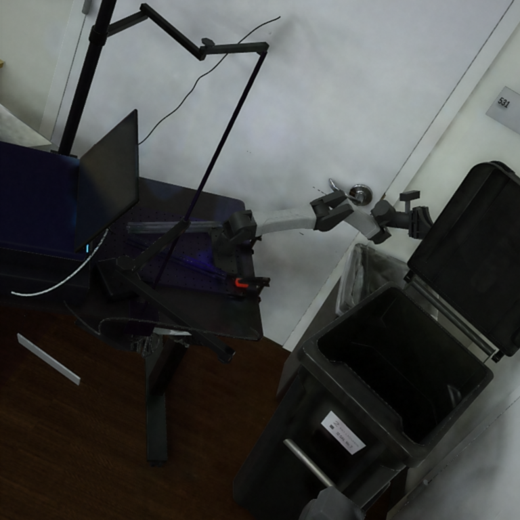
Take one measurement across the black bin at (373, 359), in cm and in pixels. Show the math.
True span ≈ 46.6 cm
Opposite edges: (348, 310), (463, 413)
Apparent span = √((463 − 348)² + (413 − 310)²) = 154 px
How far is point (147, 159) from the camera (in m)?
2.848
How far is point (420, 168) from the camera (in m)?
2.646
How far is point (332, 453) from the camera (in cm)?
231.9
